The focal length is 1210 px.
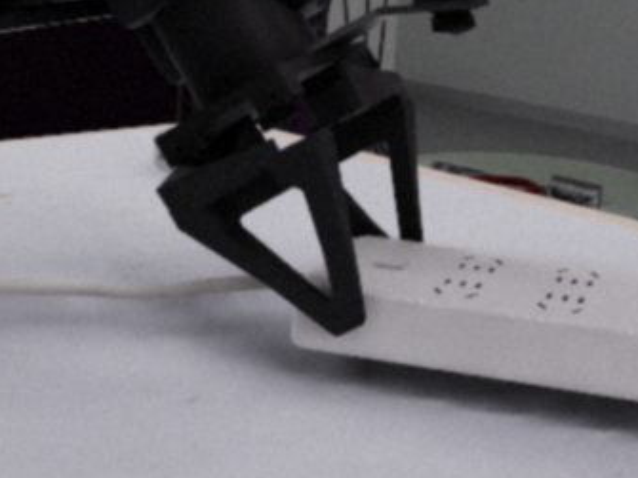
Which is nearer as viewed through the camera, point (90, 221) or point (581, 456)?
point (581, 456)

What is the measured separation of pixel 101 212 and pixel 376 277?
0.922 feet

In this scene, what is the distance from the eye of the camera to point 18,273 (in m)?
0.605

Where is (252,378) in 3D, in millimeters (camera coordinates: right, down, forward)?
(-26, 55, 488)

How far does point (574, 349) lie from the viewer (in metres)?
0.443

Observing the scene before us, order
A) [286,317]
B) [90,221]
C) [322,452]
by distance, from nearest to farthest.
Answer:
1. [322,452]
2. [286,317]
3. [90,221]

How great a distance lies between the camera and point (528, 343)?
1.473ft

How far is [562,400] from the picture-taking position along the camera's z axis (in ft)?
1.564

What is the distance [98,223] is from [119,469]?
311mm

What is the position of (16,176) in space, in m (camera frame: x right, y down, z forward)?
(-0.194, -0.041, 0.802)

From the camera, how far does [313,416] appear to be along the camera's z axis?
45.4 centimetres

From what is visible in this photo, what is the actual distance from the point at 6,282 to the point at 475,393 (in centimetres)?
20.3

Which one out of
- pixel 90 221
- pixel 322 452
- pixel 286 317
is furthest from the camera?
pixel 90 221

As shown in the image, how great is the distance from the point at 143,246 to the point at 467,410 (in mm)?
254

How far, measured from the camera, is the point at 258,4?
48.1 cm

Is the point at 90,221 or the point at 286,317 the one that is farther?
the point at 90,221

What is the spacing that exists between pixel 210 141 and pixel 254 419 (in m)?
0.117

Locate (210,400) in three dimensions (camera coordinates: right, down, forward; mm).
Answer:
(-41, 61, 464)

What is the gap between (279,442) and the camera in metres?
0.431

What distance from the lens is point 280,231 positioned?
704 mm

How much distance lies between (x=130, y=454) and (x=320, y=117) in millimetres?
159

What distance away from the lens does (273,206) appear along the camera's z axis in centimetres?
75.9
